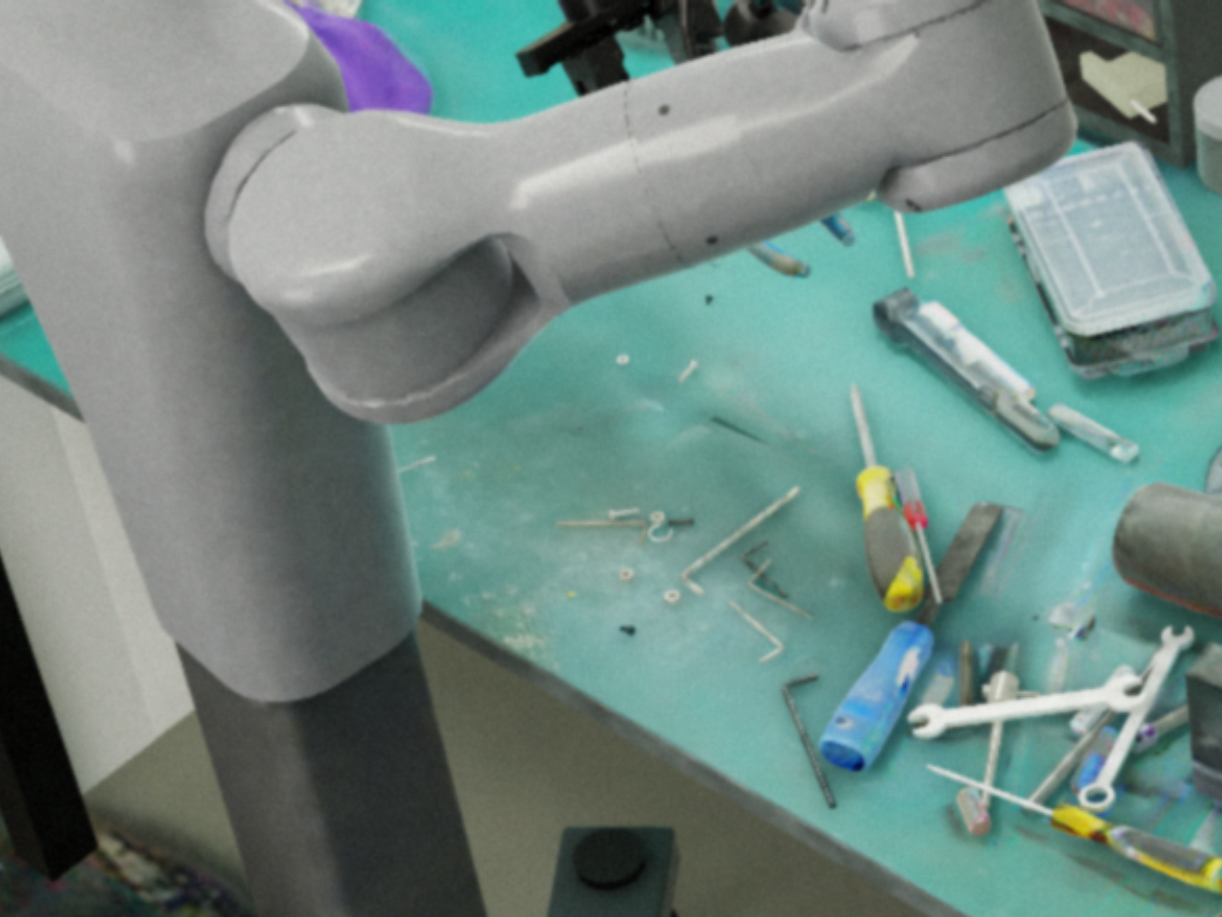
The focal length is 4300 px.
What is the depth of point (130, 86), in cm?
208.5
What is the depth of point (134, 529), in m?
2.355
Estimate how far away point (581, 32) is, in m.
2.495
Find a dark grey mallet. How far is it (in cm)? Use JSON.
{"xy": [1200, 535], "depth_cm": 239.6}
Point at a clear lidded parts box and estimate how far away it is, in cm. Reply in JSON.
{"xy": [1091, 262], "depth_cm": 259.6}
